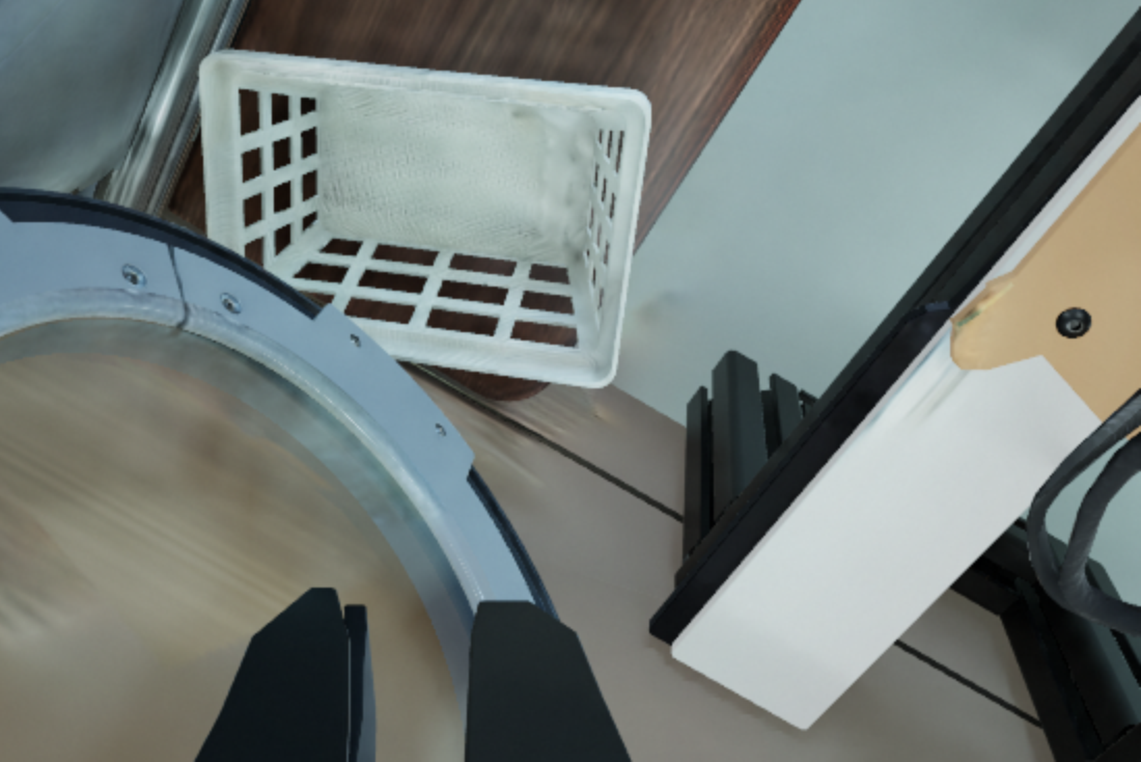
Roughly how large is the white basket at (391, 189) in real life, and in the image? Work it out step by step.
Physical span ≈ 14.7 cm
Edges: (205, 198), (634, 240)
Apparent span = √((634 − 205)² + (240 − 198)²) = 431 px
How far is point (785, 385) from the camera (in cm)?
51.1
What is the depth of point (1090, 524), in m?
0.259
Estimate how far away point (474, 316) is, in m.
0.440
